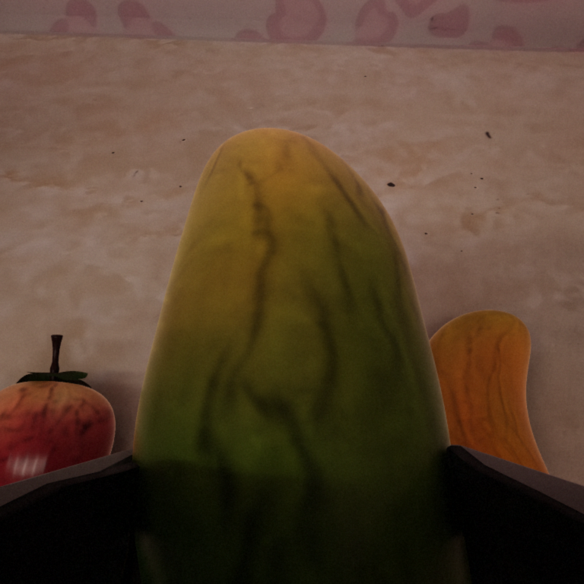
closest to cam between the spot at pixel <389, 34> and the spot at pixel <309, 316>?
spot at pixel <309, 316>
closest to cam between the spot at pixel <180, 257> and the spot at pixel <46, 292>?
spot at pixel <180, 257>
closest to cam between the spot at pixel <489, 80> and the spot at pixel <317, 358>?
spot at pixel <317, 358>
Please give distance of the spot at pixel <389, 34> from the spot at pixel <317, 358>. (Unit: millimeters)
519
